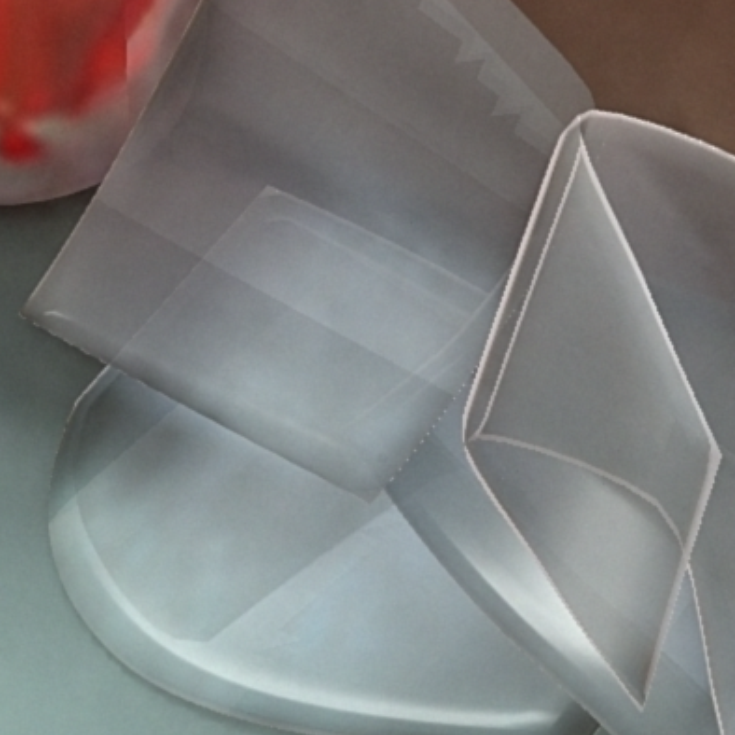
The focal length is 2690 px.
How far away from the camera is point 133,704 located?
1.866ft

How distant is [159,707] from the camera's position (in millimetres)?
568

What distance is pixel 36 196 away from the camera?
637mm

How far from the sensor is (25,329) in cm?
62.5

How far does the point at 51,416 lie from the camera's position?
2.003ft

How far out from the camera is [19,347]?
24.47 inches

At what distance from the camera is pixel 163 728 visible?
1.855 feet

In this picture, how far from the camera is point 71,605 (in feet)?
1.910

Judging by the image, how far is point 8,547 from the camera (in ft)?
1.936

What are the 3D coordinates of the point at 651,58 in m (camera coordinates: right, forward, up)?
(0.057, 0.541, 0.062)
